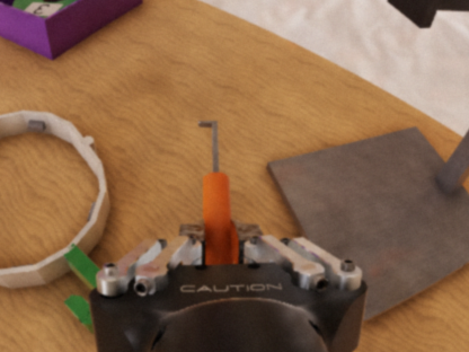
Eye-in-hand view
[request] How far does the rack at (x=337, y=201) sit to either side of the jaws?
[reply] 10.0 cm right.
